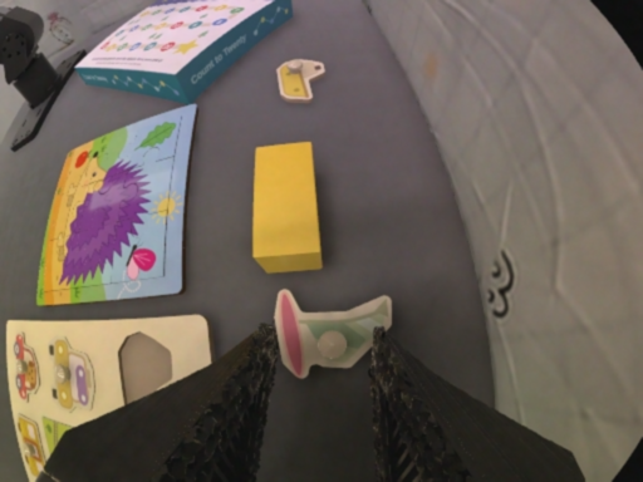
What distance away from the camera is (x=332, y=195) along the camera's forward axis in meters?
0.15

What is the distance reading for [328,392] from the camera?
119mm

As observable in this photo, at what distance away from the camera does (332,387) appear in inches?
4.72

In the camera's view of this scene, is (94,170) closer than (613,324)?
No

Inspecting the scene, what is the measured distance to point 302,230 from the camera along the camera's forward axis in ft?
0.38

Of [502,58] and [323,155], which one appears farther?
[323,155]

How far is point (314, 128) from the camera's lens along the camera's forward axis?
0.17 metres

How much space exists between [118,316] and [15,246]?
0.18 metres

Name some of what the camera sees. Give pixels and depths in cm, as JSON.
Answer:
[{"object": "yellow arch block", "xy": [293, 180], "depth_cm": 12.6}, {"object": "hedgehog puzzle board", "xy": [186, 132], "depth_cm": 16.9}]

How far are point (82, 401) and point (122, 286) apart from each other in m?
0.08

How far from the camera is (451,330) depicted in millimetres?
127

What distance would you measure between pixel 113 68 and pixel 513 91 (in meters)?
0.30

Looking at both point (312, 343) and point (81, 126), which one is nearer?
point (312, 343)

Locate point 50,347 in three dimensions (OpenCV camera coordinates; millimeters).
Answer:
(-183, 72, 115)

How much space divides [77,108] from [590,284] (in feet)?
1.42

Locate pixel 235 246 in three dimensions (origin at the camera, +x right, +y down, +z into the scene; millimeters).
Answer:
(-46, 3, 145)

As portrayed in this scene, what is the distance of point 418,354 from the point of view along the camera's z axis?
0.12 m

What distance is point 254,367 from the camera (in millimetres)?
67
